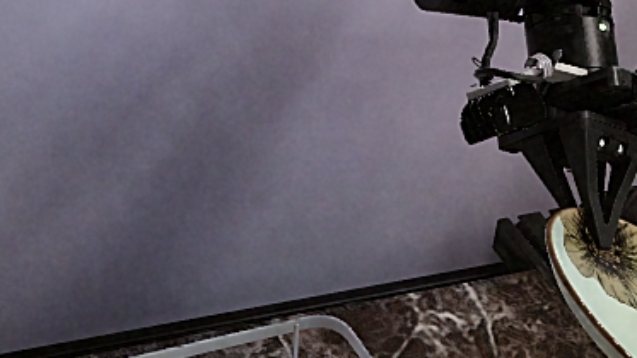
please estimate depth for the point at (494,283)
[m] 1.66
How far back from the lens is the point at (596,74) (m)? 1.27
How far is the point at (629,167) away from the point at (596,74) (m)? 0.07
Find the distance between the point at (574,324) and the camera. [m] 1.62
Can you tell me whether the point at (629,167) or the point at (540,326) is closer to the camera? point at (629,167)
I'd like the distance from the camera to the point at (444,0). [m] 1.29
